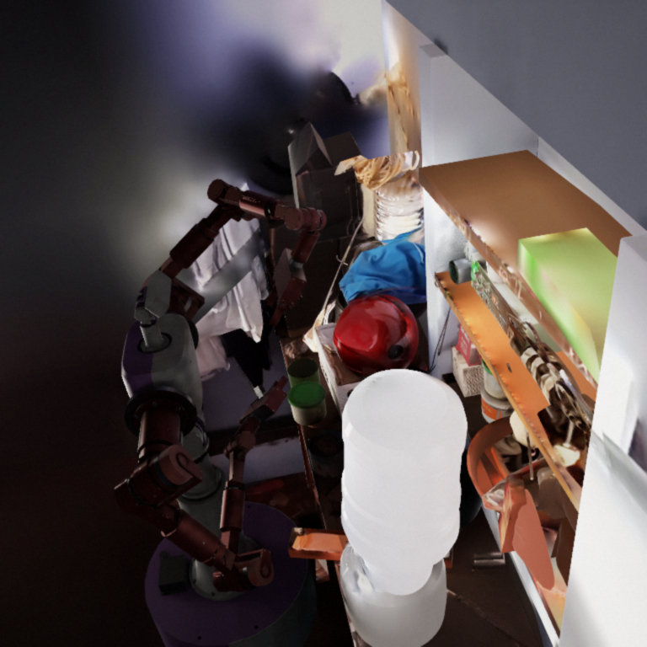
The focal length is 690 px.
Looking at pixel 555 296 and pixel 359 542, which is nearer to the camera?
pixel 555 296

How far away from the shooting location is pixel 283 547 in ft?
7.827

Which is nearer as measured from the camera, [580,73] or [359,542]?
[580,73]

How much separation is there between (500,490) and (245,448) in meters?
0.734

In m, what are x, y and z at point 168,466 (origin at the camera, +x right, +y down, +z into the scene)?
(-0.335, 0.308, 1.489)

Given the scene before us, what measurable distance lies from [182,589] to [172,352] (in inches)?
38.46

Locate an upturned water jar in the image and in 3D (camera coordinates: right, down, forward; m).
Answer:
(388, 451), at (0.111, 0.217, 1.177)

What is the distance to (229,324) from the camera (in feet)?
8.296

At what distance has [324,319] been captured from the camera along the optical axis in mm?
2397

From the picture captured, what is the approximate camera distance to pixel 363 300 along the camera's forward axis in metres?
2.041

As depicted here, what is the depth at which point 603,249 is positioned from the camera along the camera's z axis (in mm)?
1114

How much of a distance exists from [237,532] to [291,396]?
48.5 centimetres

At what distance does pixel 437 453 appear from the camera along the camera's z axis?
46.41 inches

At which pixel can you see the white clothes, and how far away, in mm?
(241,308), 2424 mm

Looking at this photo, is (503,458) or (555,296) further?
(503,458)

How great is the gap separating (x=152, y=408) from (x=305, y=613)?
105.7 cm

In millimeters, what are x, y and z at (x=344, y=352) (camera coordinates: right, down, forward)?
(63, 85, 2027)

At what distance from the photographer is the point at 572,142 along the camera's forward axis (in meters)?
0.947

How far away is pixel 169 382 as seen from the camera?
1.697 m
